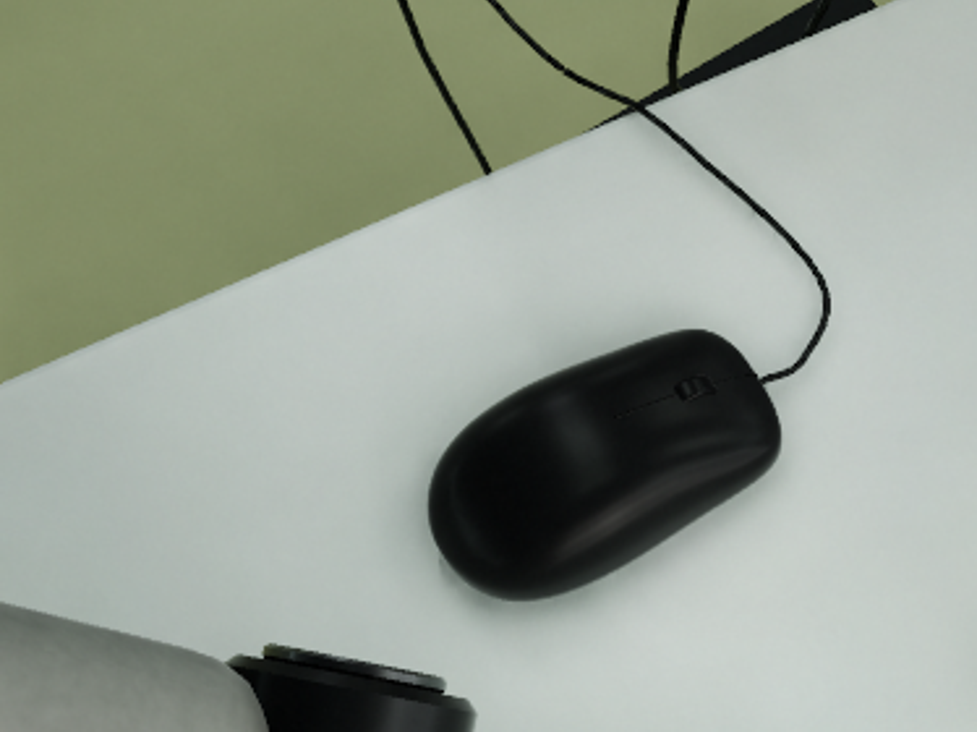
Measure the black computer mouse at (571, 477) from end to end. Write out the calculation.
Real size ≈ 11.2 cm
Edge pixels: (436, 545), (762, 382)
Size in the image = √((762 − 436)² + (545 − 382)²) = 364 px
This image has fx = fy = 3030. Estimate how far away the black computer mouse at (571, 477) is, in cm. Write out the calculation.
Distance from the camera = focal length × real size ÷ size in the image = 3030 × 11.2 ÷ 364 = 93.2 cm
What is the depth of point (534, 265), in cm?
98.2
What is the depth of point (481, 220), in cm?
99.1
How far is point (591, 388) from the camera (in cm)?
92.1
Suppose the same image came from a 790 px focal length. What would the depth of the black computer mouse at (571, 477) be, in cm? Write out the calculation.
Distance from the camera = focal length × real size ÷ size in the image = 790 × 11.2 ÷ 364 = 24.3 cm
